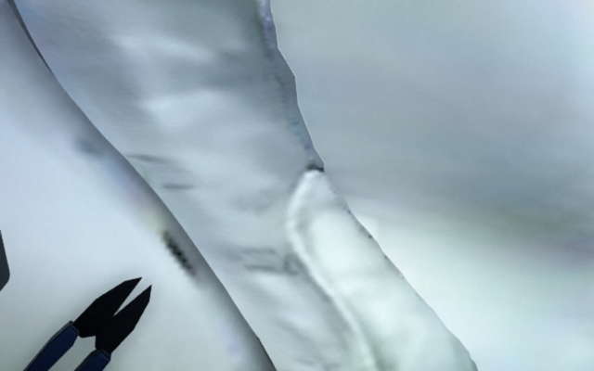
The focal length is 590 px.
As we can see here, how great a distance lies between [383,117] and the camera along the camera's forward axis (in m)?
0.217

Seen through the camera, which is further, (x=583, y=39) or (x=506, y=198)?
(x=506, y=198)

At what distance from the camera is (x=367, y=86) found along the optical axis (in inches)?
8.22

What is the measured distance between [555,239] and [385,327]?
0.275 feet

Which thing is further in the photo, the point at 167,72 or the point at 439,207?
the point at 439,207

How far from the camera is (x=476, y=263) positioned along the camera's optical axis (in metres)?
0.265

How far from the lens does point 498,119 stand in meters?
0.196

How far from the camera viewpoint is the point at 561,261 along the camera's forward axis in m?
0.251

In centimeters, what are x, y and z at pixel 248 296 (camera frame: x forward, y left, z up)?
(27.3, 2.3, -5.1)

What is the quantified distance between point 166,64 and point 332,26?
0.060 m

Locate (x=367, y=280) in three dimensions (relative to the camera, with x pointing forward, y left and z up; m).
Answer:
(0.266, -0.032, -0.043)

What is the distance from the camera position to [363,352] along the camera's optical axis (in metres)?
0.270

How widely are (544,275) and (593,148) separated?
8.9cm

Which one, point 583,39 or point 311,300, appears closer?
point 583,39

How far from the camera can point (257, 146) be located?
236 millimetres

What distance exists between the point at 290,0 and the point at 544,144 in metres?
0.097

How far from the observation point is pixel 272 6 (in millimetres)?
197
